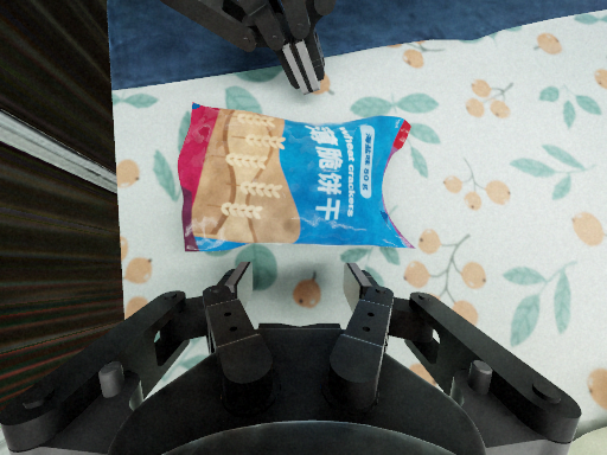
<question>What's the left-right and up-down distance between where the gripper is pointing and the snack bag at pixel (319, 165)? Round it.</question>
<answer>Right 1 cm, up 7 cm.</answer>
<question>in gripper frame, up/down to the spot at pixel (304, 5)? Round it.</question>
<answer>Up 16 cm.</answer>
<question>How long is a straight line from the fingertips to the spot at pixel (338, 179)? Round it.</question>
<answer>Around 7 cm.</answer>
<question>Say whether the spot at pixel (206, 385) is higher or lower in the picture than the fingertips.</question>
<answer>Lower.</answer>
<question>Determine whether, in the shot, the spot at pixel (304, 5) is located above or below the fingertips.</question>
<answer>Above.</answer>
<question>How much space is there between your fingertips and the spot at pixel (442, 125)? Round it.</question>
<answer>Around 19 cm.</answer>
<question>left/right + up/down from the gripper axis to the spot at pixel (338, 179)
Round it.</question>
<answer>Right 3 cm, up 6 cm.</answer>
